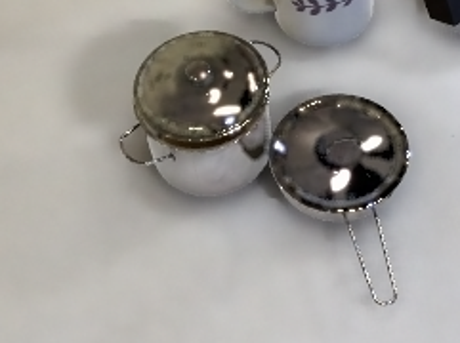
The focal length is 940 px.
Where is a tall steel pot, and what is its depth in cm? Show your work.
Location: (222, 164)
Opposite edges: (122, 154), (268, 141)
Span in pixels = sqrt((268 - 122)^2 + (154 - 141)^2) = 147 px
Actual span ≈ 10.4 cm
Distance = focal length * actual span / span in pixels = 940 * 10.4 / 147 = 66.5 cm
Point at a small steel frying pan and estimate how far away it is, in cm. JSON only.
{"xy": [329, 216], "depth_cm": 65.3}
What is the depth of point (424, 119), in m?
0.71
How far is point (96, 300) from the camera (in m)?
0.64
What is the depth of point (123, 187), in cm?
69.2
